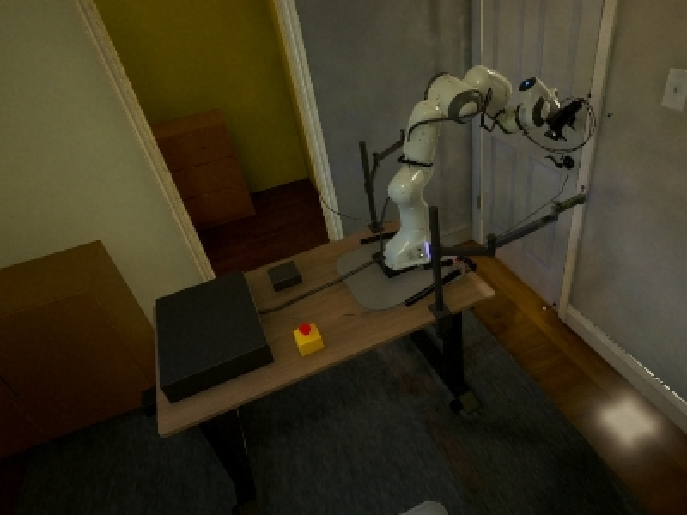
farther from camera: point x=373, y=404 or the small dark grey box @ x=287, y=272? Point x=373, y=404 is further away.
Estimate the distance from the camera to the control box @ x=198, y=354. Round it. Maybe 1.5 m.
The emergency stop box @ x=306, y=335 — depth? Round it. It's roughly 1.5 m from the lens.
What's the z-distance of point x=468, y=237 from the camera? Round it. 3.2 m or so.
Find the depth of point x=653, y=227. Round it. Looks like 1.7 m.
